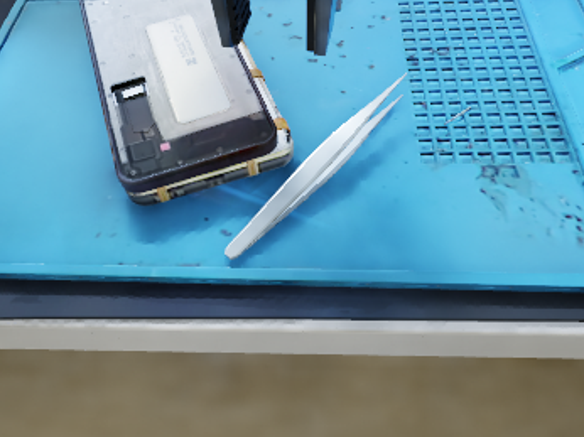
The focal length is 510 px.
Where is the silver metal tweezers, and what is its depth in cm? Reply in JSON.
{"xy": [284, 198], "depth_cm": 20.9}
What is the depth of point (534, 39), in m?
0.261
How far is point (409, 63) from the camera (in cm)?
26.3
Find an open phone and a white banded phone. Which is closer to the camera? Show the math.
Open phone: at (178, 61), depth ≈ 24.5 cm
White banded phone: at (287, 142), depth ≈ 22.1 cm
Depths: 22.1 < 24.5
Answer: white banded phone
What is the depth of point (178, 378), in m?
0.961
